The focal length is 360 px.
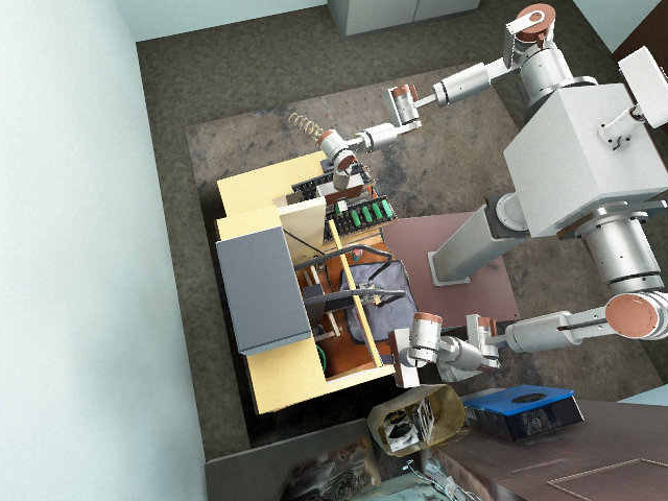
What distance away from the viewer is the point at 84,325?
1.033 meters

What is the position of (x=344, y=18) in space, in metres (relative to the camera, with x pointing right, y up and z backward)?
(0.072, 1.624, -2.556)

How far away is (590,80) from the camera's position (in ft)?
3.064

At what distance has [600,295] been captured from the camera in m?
2.170

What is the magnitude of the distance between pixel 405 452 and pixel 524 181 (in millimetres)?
1150

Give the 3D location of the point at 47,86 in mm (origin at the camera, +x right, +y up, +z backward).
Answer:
(-973, 558, -1183)

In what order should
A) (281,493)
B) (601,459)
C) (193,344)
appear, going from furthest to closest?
(193,344), (281,493), (601,459)

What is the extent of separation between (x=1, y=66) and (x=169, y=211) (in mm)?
1256

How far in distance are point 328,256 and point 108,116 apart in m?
1.493

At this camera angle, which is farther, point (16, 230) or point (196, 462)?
point (196, 462)

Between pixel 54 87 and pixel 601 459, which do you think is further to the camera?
pixel 54 87

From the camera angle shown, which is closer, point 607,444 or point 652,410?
point 607,444

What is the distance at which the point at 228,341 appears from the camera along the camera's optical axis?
1.950 m

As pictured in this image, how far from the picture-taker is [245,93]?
2518 mm

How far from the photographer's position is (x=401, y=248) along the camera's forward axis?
6.128 ft

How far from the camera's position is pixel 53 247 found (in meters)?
0.984

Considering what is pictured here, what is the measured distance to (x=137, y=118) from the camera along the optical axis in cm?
214.5

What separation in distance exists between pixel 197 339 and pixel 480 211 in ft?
5.042

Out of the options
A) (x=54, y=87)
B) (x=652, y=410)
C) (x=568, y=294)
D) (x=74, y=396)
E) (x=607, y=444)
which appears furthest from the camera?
(x=568, y=294)

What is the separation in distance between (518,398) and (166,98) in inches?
105.54

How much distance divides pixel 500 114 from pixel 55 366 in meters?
2.786

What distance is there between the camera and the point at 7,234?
0.820 m

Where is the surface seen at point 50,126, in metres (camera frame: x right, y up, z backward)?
(-0.923, 0.402, -1.135)
